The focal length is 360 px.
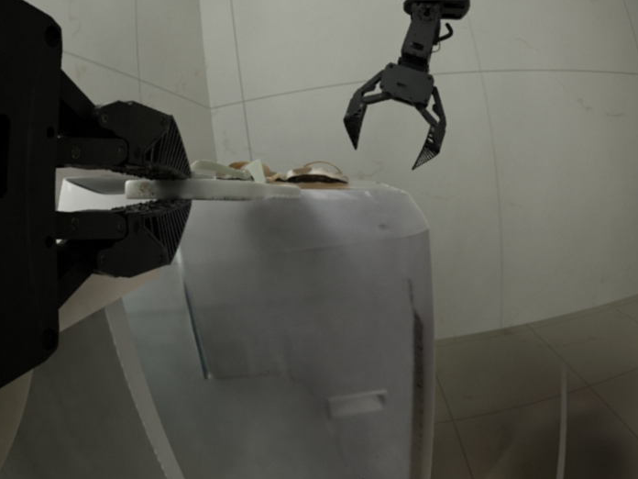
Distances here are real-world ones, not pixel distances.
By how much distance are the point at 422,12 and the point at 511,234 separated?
4.981ft

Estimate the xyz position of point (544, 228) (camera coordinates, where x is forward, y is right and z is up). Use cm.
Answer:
(165.5, 118.3, 4.9)

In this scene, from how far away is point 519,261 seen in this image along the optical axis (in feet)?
5.573

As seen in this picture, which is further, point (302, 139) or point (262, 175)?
point (302, 139)

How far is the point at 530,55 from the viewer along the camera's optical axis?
149.6 centimetres

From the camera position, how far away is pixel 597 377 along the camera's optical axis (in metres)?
1.125

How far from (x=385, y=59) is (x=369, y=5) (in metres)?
0.300

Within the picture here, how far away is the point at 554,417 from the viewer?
3.303 ft

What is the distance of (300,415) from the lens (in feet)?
1.637

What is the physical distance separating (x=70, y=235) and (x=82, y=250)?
17 mm

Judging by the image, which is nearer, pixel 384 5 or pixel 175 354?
pixel 175 354

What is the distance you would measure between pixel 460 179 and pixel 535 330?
2.958 feet

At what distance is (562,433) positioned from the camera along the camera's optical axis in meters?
0.915

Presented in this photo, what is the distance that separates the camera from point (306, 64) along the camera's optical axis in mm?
1616

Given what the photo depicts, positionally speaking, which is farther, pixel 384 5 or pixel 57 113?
pixel 384 5

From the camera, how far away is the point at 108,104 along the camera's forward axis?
0.331ft

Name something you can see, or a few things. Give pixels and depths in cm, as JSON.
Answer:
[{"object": "flip flop", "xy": [248, 193], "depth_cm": 19.7}, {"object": "beige sandal", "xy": [328, 175], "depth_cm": 63.0}]

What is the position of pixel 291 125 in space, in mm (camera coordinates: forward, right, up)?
(1678, -132, 547)
